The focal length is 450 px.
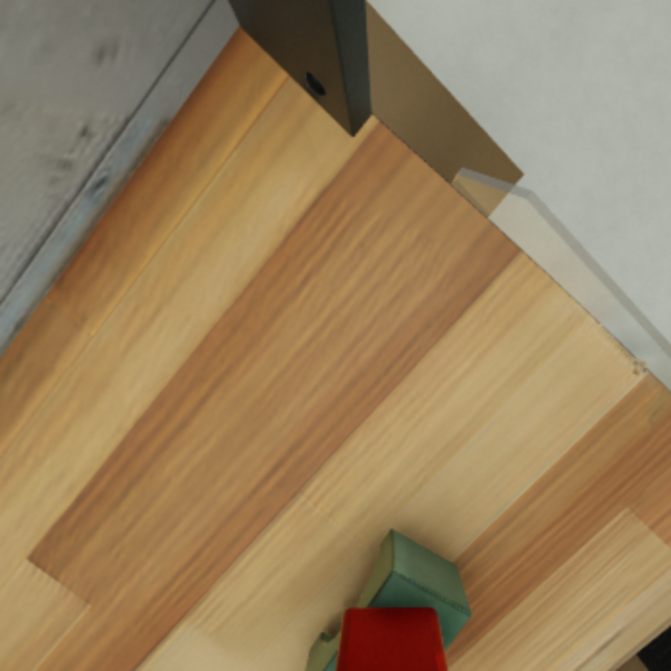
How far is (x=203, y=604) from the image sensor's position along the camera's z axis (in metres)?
0.160

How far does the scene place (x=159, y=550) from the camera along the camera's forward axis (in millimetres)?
162

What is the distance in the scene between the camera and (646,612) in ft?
0.461

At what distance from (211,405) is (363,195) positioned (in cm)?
8.5

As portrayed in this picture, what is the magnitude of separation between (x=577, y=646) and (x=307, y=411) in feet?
0.451

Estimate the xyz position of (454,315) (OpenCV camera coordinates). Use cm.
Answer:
(4.1, -0.4, 14.8)

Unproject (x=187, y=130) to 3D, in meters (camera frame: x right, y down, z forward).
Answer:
(-0.042, -0.058, 0.156)

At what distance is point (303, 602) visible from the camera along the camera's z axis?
0.511 ft

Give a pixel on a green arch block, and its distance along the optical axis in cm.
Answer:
(427, 575), 12.9 cm

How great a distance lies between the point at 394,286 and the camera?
150mm

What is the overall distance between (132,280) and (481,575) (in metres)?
0.159

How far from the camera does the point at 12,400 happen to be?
16.6 cm

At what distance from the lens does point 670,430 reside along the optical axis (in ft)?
0.458

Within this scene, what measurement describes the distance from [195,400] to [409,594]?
0.096m

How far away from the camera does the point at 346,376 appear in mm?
152

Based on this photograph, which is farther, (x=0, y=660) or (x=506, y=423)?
(x=0, y=660)

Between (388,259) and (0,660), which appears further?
(0,660)
